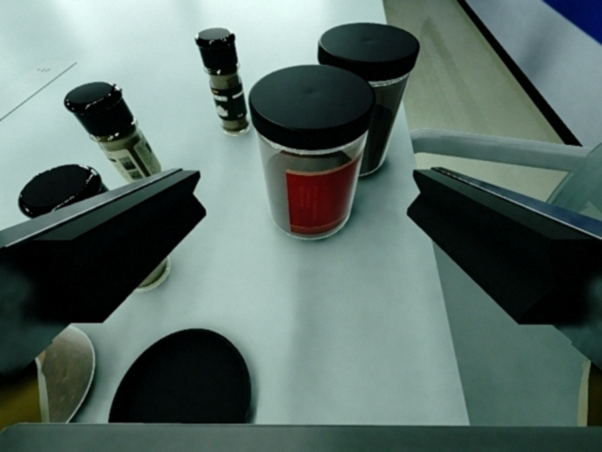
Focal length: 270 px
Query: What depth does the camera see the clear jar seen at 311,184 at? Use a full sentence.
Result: The clear jar seen at 311,184 appears at a camera distance of 7.4in.
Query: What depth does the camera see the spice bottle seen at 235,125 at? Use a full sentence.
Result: The spice bottle seen at 235,125 appears at a camera distance of 13.2in.
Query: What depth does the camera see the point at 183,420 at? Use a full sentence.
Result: The point at 183,420 appears at a camera distance of 6.7in.
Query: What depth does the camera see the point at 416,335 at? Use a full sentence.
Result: The point at 416,335 appears at a camera distance of 7.9in.
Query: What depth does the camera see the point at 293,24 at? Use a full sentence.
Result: The point at 293,24 appears at a camera distance of 22.5in.
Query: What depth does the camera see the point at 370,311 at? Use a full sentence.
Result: The point at 370,311 appears at a camera distance of 8.4in.
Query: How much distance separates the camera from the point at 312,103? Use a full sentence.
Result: From where the picture was taken, the point at 312,103 is about 6.7in away.
